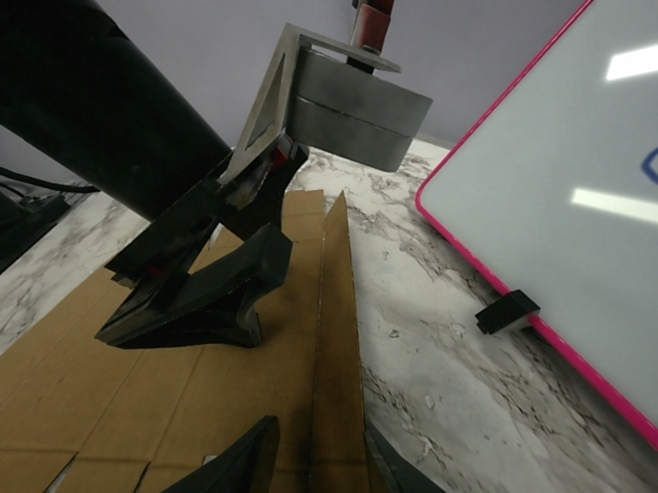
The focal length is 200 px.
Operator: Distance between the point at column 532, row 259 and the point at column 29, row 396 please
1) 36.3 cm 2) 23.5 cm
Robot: 1
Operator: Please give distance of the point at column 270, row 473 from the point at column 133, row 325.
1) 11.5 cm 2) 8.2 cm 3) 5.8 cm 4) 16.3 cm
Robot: 2
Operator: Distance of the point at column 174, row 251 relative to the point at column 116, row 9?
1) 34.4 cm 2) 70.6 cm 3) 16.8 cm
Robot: 2
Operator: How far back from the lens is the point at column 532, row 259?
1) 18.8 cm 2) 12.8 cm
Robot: 2
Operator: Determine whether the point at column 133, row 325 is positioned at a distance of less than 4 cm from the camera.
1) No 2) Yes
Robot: 1
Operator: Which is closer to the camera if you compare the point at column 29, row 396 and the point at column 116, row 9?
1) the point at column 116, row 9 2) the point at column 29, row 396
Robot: 2
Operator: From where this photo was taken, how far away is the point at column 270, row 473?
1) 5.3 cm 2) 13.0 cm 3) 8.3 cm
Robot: 3
